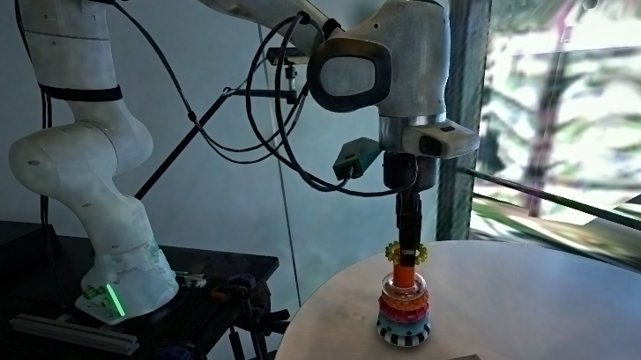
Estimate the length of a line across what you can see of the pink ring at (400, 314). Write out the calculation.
Physical size ≈ 8.7 cm
Edges: (379, 307), (425, 314)
Apparent size = √((425 − 379)² + (314 − 307)²) = 47 px
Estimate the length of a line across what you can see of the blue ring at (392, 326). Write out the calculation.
Physical size ≈ 8.7 cm
Edges: (381, 322), (427, 324)
Apparent size = √((427 − 381)² + (324 − 322)²) = 46 px
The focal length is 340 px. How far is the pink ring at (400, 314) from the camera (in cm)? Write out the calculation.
Depth = focal length × physical size ÷ apparent size = 340 × 8.7 ÷ 47 = 62.9 cm
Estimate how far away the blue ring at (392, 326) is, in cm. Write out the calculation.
Depth = focal length × physical size ÷ apparent size = 340 × 8.7 ÷ 46 = 64.3 cm
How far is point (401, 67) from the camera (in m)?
0.40
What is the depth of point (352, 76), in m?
0.41
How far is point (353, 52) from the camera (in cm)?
39.4
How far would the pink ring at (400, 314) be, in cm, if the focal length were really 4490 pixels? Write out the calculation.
Depth = focal length × physical size ÷ apparent size = 4490 × 8.7 ÷ 47 = 831.1 cm
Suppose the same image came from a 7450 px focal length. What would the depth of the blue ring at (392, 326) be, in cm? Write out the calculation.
Depth = focal length × physical size ÷ apparent size = 7450 × 8.7 ÷ 46 = 1409.0 cm
